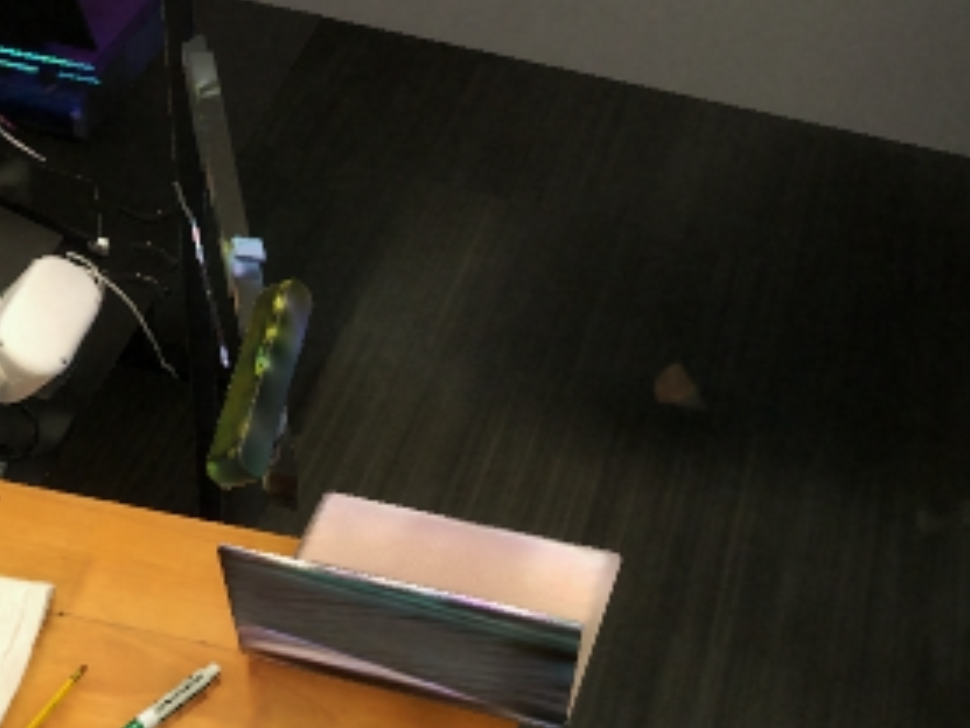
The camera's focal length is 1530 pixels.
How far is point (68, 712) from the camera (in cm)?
138.5
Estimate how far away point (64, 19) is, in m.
2.138
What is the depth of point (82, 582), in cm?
149.1
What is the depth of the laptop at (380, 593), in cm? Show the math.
Physical size ≈ 31.5 cm
Endpoints: (217, 555), (591, 643)
Size in the image = √((591 - 217)² + (643 - 555)²) = 384 px
Depth = focal length · physical size / size in the image = 1530 · 31.5 / 384 = 125.5 cm
